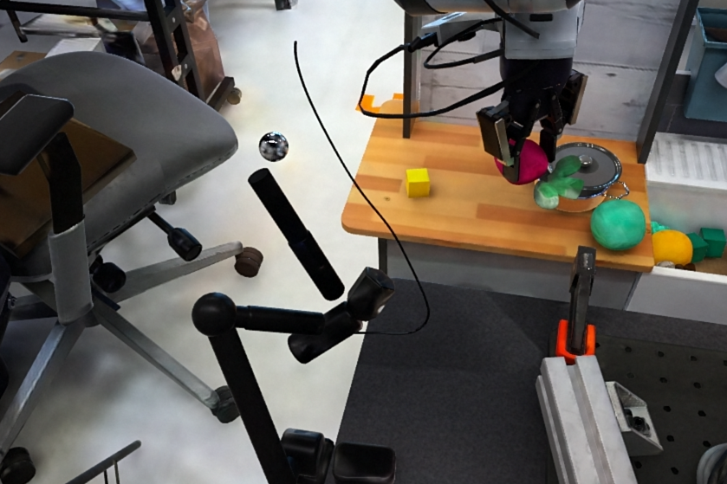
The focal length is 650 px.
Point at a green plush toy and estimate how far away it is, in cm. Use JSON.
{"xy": [617, 224], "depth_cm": 77.2}
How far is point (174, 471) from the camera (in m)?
1.240
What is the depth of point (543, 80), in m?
0.666
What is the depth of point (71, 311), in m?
0.941
